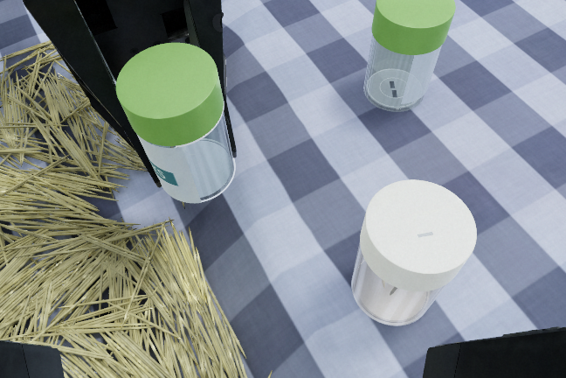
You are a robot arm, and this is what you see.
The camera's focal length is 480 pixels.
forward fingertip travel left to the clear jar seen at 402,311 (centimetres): 11.9
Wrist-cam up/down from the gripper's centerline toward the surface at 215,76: up
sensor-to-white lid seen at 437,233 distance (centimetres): 21.9
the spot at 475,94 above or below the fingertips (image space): above
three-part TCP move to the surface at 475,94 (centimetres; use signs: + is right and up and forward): [17.2, 1.0, 27.8]
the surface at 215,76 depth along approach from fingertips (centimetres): 14.0
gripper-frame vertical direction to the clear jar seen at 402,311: down
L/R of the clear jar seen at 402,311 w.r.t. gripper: right
